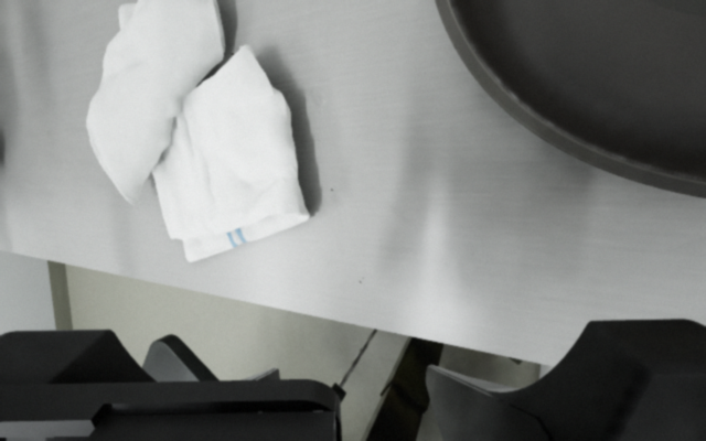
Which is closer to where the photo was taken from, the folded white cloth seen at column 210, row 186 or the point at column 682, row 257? point at column 682, row 257
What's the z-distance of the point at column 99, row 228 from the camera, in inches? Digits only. 16.3
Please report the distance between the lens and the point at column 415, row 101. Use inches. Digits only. 8.8
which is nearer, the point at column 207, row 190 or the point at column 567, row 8 point at column 567, row 8
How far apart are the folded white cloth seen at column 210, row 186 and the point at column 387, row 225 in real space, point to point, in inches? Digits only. 7.2
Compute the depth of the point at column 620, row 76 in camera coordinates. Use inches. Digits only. 6.7
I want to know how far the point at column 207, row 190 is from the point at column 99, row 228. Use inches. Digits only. 9.7
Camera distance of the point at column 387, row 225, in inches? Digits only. 9.5
